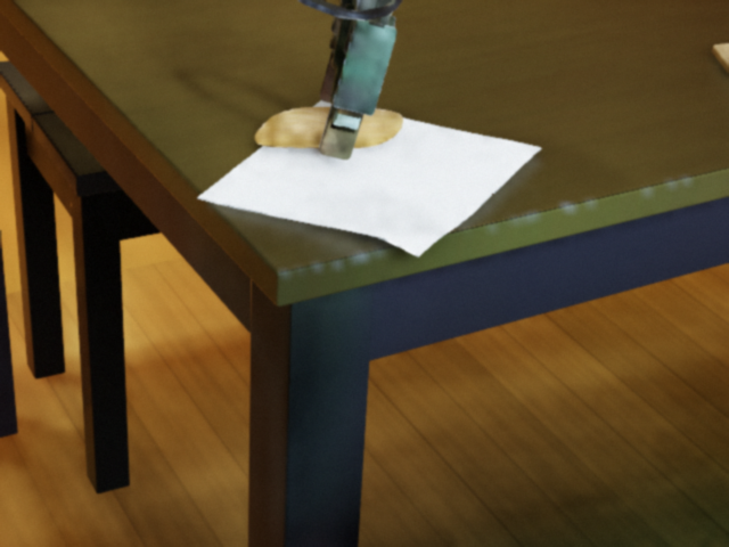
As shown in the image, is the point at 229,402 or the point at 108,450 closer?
the point at 108,450

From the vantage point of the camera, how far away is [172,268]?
231.3 centimetres

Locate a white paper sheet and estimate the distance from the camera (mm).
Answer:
(402, 193), 941 mm

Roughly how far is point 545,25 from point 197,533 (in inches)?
32.66

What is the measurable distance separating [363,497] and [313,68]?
843 mm

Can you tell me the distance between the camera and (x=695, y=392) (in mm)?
2082

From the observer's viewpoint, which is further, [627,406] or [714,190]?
[627,406]

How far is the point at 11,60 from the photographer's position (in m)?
1.356

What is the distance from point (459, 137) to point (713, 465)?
3.466ft

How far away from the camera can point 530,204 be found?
943 mm

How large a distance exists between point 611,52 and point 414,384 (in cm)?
95.1

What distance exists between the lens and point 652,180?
38.70 inches

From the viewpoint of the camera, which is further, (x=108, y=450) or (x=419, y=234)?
(x=108, y=450)

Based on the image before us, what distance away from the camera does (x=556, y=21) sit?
1243 millimetres

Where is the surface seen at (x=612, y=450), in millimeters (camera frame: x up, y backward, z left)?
(-238, -1952, -333)

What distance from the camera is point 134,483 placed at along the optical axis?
6.043 ft

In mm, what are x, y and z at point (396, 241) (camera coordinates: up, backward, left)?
(19, -871, -19)

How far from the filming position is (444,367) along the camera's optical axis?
210.6cm
